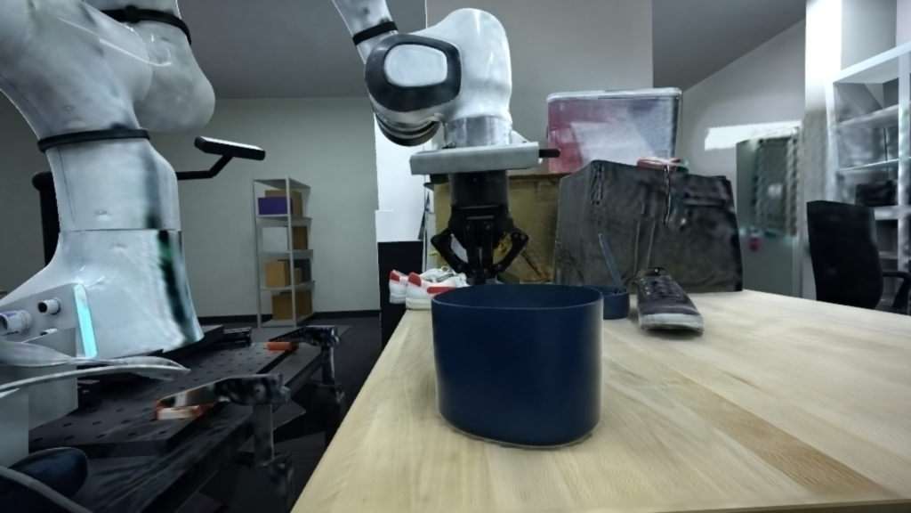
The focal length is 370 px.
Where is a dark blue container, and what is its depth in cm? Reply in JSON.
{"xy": [534, 393], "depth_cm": 24.2}
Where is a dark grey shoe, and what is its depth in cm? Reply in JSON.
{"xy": [664, 299], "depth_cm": 54.7}
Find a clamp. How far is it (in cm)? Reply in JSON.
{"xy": [319, 411], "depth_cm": 54.4}
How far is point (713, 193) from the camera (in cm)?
84.4
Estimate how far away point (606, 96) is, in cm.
123.5
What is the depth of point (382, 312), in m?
2.35
